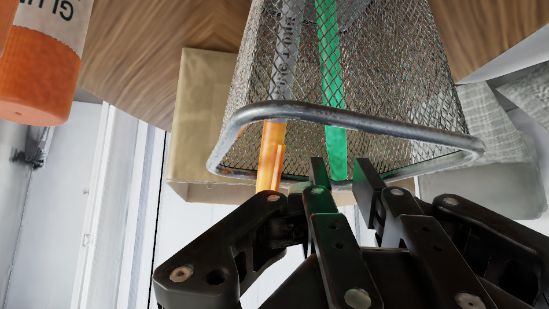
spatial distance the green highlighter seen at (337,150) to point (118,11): 0.173 meters.
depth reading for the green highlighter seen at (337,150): 0.172 meters.
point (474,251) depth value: 0.114 meters.
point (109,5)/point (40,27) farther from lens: Point (109,5).
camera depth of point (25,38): 0.091 meters.
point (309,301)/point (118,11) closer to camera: Point (309,301).
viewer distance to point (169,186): 0.233 meters.
